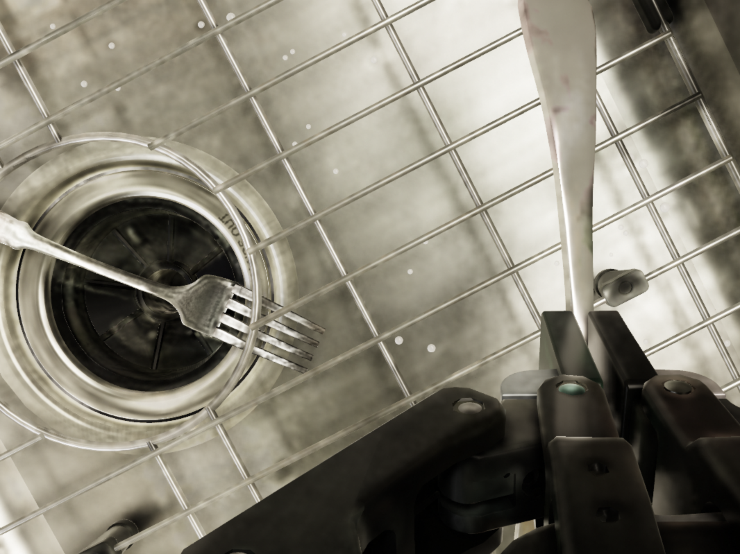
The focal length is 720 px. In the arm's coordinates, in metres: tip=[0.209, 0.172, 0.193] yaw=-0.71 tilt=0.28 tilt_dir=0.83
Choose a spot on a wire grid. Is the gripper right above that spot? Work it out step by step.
Wire grid: pixel (114, 543)
Where the gripper would land: (512, 295)
Gap right in the picture ≈ -0.164 m
Gap up in the picture ≈ -0.096 m
Picture right, in the arm's axes = (cos(yaw), sin(yaw)) = (cos(-0.71), sin(-0.71)) = (0.758, -0.652)
Picture up, in the arm's axes = (-sin(yaw), cos(yaw)) = (0.652, 0.758)
Move = gap right * picture right + gap up * picture up = -0.164 * (0.758, -0.652) + (-0.096) * (0.652, 0.758) = (-0.187, 0.034) m
Target = tip + move = (0.209, 0.172) + (-0.187, 0.034) = (0.022, 0.206) m
Length of the move = sqrt((-0.187)^2 + 0.034^2) = 0.190 m
Lined up (within 0.02 m)? 0.190 >= 0.02, so no
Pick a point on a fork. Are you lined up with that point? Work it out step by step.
Fork: pixel (209, 300)
Where the gripper would land: (512, 295)
Gap right in the picture ≈ -0.132 m
Gap up in the picture ≈ -0.001 m
Picture right, in the arm's axes = (cos(yaw), sin(yaw)) = (cos(-0.71), sin(-0.71)) = (0.758, -0.652)
Picture up, in the arm's axes = (-sin(yaw), cos(yaw)) = (0.652, 0.758)
Move = gap right * picture right + gap up * picture up = -0.132 * (0.758, -0.652) + (-0.001) * (0.652, 0.758) = (-0.101, 0.085) m
Target = tip + move = (0.209, 0.172) + (-0.101, 0.085) = (0.108, 0.257) m
Length of the move = sqrt((-0.101)^2 + 0.085^2) = 0.132 m
Lined up (within 0.02 m)? 0.132 >= 0.02, so no
